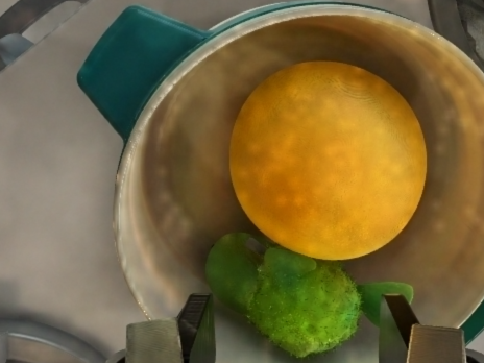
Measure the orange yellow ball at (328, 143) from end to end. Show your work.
Physical size ≈ 6.1 cm
Endpoints: (328, 61), (328, 259)
Size in pixels = 259 − 61 = 198 px
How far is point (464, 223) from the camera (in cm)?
20.4
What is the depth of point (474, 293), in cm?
18.7
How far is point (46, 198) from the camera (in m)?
0.24
